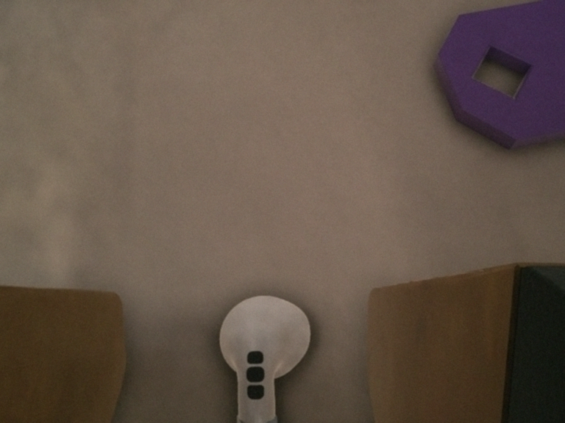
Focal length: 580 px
1. Camera-to-purple tag at (x=499, y=40) range?
Options: 0.137 metres | 0.237 metres | 0.079 metres | 0.046 metres
0.137 metres
2. How far are the fingers' ends from the point at (x=461, y=71)?
Options: 0.119 metres | 0.177 metres | 0.080 metres
0.080 metres
3. Tell me the along-axis distance from the gripper's tips to the point at (x=346, y=302).
0.019 metres
4. What's the distance to the point at (x=157, y=252) from the camera position?
Options: 0.119 metres | 0.214 metres
0.119 metres
5. Do you need to move left to be aligned with the point at (x=157, y=252)?
Options: No | Yes
Yes
6. Is the purple tag at (x=499, y=40) located on the left relative to the gripper in this image?
Options: Yes | No
No
7. Determine whether the gripper is lined up with the point at (x=346, y=302) to a tolerance of 0.0096 metres.
Options: Yes | No
No
